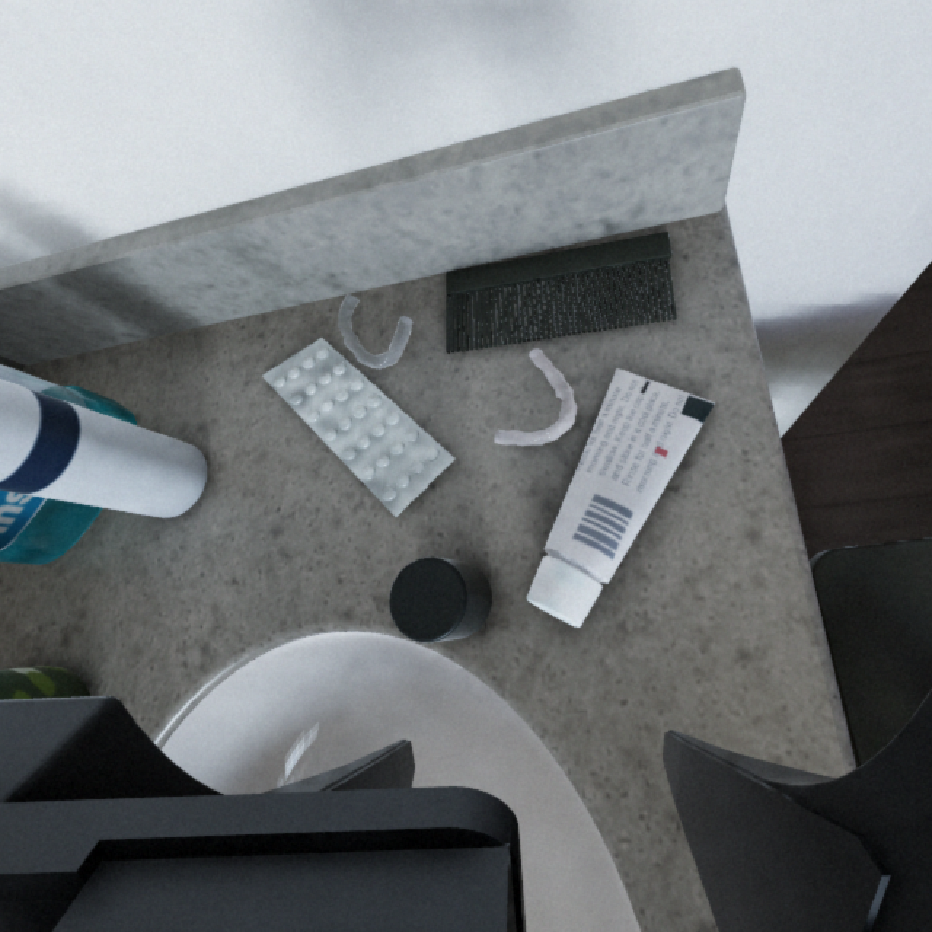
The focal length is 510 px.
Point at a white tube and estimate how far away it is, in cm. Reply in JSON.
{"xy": [596, 524], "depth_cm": 25.2}
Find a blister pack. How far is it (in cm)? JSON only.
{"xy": [299, 380], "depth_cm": 35.1}
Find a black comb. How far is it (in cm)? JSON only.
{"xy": [543, 268], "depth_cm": 32.8}
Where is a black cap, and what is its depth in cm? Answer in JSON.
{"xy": [449, 607], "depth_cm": 24.5}
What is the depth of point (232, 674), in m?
0.321
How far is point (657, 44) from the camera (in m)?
0.235
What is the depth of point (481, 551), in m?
0.295
